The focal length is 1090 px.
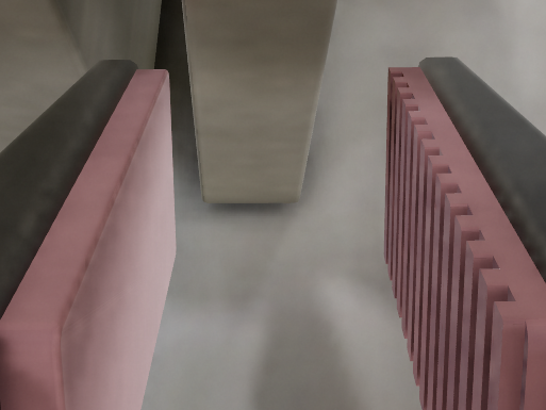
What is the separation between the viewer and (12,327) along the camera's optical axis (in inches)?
2.04

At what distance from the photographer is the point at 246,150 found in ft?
0.451

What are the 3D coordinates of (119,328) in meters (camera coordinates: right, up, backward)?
(-0.010, -0.008, -0.071)

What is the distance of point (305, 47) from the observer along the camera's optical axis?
0.355 ft

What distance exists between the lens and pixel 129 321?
0.075 meters

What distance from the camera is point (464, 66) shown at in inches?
3.94

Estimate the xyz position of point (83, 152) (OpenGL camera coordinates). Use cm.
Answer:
(-1.3, 0.4, -7.7)

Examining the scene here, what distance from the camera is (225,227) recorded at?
0.529ft

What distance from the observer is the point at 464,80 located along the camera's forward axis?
0.310ft

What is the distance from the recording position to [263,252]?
0.160 meters

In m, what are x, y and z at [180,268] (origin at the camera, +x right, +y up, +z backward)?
(-0.014, -0.009, -0.160)

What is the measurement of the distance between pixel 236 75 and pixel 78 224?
2.08 inches

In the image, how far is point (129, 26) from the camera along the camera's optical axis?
142mm

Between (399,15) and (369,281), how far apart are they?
43 mm
